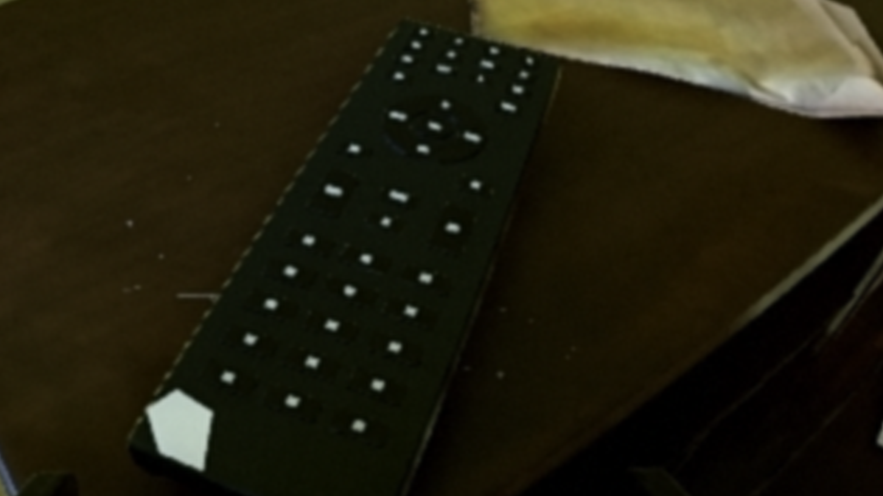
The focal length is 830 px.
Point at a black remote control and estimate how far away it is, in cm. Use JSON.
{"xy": [334, 270], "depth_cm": 17.7}
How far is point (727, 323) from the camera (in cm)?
20.3
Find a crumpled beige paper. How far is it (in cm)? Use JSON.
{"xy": [626, 4], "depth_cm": 29.2}
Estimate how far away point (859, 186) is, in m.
0.240
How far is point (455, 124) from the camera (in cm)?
20.9
